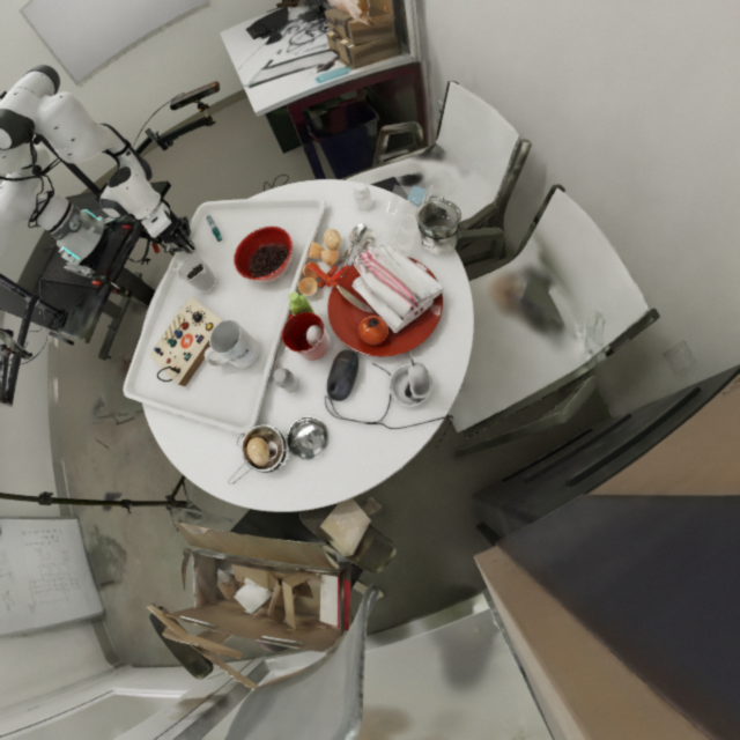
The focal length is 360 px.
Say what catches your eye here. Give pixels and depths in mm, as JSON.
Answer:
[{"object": "metal pot", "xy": [437, 221], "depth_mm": 809}, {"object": "white chair", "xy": [544, 317], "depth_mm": 1026}, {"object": "open cardboard carton", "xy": [216, 579], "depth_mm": 916}, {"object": "red plate", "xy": [341, 317], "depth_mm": 810}, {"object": "red mug", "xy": [296, 337], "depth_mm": 807}]

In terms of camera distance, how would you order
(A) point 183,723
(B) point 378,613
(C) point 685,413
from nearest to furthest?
(C) point 685,413, (A) point 183,723, (B) point 378,613

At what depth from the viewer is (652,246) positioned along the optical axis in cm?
71.6

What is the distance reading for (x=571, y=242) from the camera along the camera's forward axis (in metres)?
0.86

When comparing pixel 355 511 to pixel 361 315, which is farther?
pixel 361 315

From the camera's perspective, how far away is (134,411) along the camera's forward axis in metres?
1.69

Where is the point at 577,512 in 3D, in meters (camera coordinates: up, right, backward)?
(-0.178, 0.259, -0.378)

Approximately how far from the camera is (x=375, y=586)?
74.9cm

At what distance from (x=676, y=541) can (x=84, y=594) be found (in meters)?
2.43

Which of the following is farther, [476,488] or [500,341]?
[476,488]

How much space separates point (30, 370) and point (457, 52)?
114.79 inches

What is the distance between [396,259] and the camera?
77.3 centimetres

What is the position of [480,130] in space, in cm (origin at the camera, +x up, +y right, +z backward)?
(85.0, 39.1, -105.3)

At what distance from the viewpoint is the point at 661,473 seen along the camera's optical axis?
32.1 cm

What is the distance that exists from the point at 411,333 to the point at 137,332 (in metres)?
1.83

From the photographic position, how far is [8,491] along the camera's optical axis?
1.18 metres

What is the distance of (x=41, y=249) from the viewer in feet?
3.11

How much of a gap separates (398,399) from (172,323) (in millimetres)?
622
